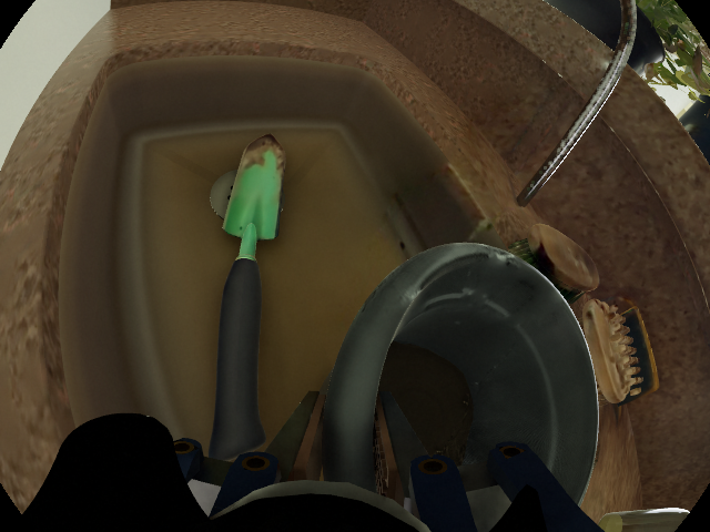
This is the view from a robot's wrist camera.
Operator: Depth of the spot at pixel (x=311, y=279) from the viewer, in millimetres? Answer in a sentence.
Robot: The camera is 275mm from the spot at pixel (x=311, y=279).
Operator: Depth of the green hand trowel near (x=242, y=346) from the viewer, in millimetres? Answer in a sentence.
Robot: The camera is 183mm from the green hand trowel near (x=242, y=346).
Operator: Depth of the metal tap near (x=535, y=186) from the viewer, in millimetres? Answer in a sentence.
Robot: The camera is 261mm from the metal tap near (x=535, y=186).
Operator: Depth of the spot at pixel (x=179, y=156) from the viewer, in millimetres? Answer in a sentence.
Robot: The camera is 277mm from the spot at pixel (x=179, y=156).
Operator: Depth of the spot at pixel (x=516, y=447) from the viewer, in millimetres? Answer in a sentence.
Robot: The camera is 48mm from the spot at pixel (x=516, y=447).
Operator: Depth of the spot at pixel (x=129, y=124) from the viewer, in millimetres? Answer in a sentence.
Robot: The camera is 252mm from the spot at pixel (x=129, y=124).
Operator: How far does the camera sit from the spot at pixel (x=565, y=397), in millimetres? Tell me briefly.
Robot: Estimated at 159mm.
